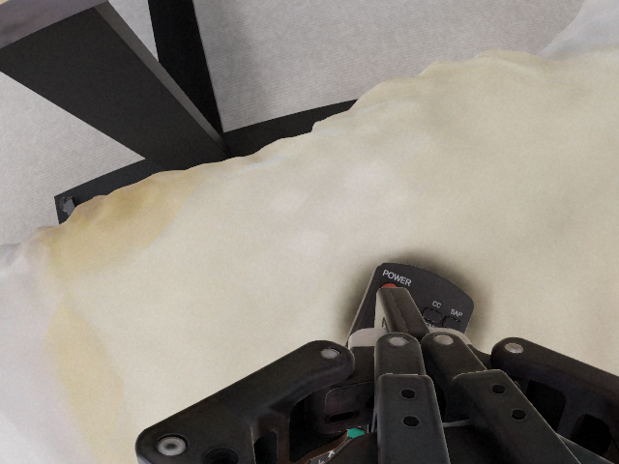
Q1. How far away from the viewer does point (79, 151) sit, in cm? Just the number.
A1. 91

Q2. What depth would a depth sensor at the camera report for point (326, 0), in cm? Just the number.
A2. 94

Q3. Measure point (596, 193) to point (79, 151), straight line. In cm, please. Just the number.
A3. 95

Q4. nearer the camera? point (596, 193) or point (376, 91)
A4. point (596, 193)

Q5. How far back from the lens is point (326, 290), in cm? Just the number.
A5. 21

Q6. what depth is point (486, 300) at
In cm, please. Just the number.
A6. 21

